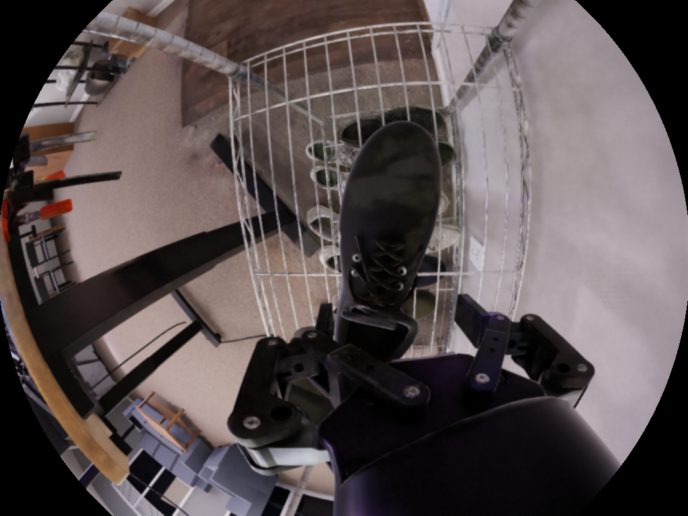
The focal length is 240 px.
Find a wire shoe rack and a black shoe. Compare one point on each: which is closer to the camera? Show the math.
Wire shoe rack: at (486, 57), depth: about 22.1 cm
Black shoe: at (394, 254), depth: about 19.7 cm
Comparison: 19.7 < 22.1
Closer: black shoe
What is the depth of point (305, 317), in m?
1.089
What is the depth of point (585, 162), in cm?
13.5
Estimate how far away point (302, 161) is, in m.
0.852
